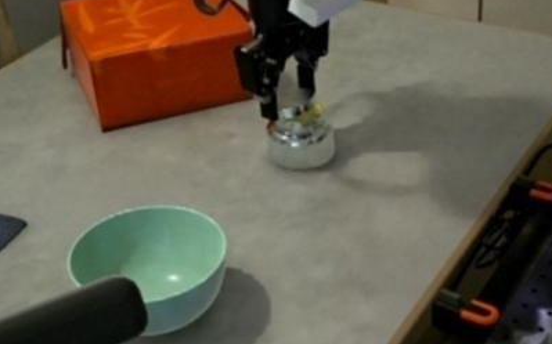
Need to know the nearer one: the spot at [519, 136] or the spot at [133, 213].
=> spot at [133, 213]
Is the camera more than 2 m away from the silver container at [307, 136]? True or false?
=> false
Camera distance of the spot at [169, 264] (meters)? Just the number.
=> 1.08
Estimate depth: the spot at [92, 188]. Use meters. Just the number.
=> 1.24
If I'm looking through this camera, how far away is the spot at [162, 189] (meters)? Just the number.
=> 1.23
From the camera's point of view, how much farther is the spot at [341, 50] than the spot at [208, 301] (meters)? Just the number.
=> 0.51
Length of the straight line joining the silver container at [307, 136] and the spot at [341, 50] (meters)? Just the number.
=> 0.32
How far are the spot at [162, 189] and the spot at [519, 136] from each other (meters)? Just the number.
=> 0.44
